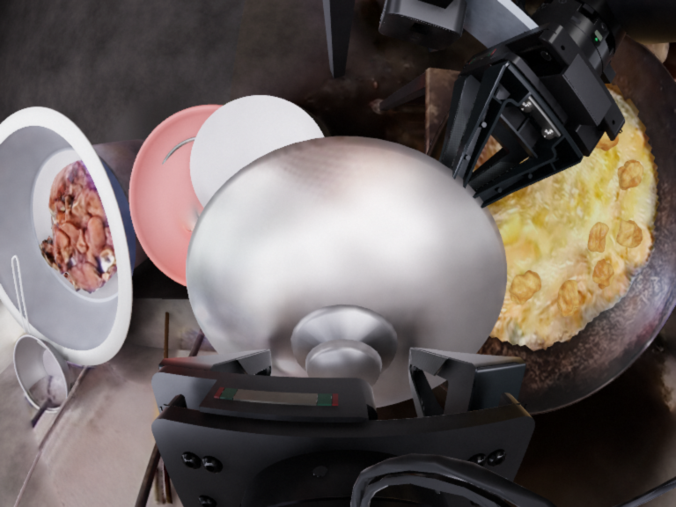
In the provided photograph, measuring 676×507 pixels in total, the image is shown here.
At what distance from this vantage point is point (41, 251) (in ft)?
2.17

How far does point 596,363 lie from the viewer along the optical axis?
0.46 m

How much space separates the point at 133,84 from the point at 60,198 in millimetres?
675

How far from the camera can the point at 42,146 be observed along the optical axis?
0.56m

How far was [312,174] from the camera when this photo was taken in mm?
140

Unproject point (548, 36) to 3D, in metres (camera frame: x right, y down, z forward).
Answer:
(0.089, -0.091, 0.086)

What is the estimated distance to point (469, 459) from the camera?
62 mm

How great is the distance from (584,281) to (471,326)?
48.5 cm

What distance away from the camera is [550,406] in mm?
456

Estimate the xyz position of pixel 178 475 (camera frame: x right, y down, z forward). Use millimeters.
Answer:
(-46, 64, 64)

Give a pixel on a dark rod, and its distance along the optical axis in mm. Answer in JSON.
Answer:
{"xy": [147, 475], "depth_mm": 427}

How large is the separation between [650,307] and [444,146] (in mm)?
674

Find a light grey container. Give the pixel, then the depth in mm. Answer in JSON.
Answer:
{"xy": [27, 358], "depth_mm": 627}

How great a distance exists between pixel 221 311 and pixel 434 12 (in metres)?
0.20

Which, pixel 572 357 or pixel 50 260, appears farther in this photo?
pixel 50 260

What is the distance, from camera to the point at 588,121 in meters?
0.10

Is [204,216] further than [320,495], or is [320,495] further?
[204,216]

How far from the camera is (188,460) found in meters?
0.06

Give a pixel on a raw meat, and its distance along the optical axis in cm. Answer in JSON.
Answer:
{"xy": [90, 275], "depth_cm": 71.9}

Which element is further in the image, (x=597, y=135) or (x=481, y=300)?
(x=481, y=300)
